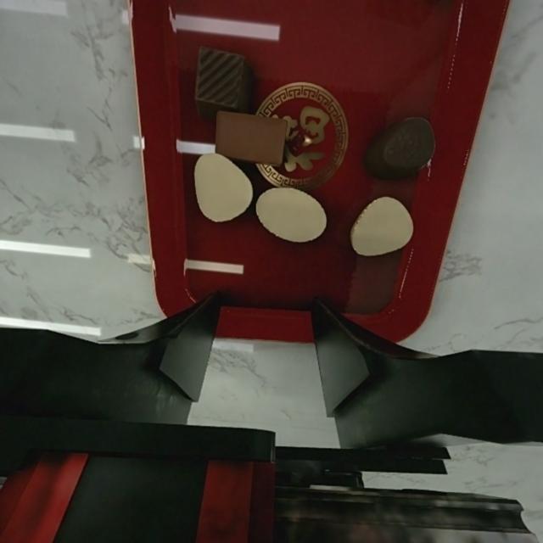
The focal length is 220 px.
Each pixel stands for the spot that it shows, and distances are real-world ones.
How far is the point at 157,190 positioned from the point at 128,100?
0.06 m

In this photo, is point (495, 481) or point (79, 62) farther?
point (495, 481)

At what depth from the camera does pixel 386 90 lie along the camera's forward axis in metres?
0.12

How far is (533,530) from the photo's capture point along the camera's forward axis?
0.705 feet

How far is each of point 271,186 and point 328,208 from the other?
0.04m

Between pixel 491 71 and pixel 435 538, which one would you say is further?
pixel 491 71

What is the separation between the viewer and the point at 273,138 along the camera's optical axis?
0.379 feet

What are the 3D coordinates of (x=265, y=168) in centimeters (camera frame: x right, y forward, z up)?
(-0.3, 13.3, 6.2)

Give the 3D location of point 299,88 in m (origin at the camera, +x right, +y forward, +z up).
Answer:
(0.015, 0.122, 0.100)

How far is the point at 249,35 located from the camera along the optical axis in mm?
117

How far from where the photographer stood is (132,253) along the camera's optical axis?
153 millimetres

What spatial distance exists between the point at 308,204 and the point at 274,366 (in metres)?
0.12

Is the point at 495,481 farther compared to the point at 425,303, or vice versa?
the point at 495,481

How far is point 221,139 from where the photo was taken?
11.7 cm

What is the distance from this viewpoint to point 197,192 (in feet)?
0.40

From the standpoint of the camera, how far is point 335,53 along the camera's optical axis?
118mm

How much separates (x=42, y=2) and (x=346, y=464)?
0.25 metres
